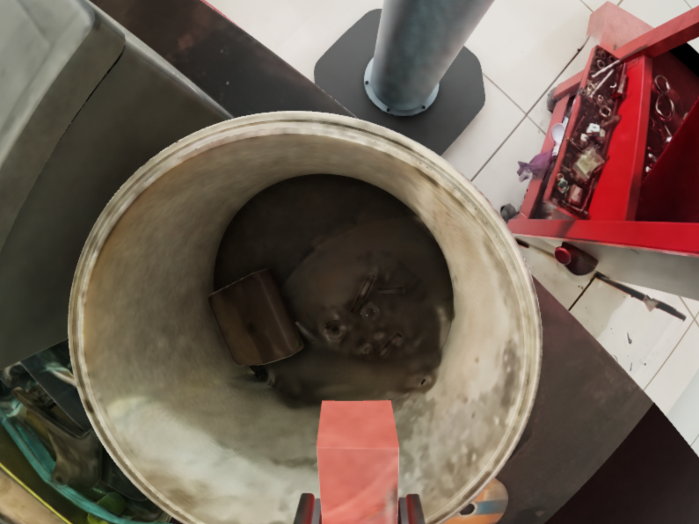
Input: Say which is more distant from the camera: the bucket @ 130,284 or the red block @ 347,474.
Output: bucket
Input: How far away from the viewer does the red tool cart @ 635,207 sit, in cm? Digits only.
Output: 56
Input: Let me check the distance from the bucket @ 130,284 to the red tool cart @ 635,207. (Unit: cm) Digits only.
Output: 70
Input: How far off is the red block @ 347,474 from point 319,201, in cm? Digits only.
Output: 19
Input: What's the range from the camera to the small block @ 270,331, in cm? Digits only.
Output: 27
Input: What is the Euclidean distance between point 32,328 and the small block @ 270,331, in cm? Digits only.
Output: 15
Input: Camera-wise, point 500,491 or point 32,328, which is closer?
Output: point 32,328
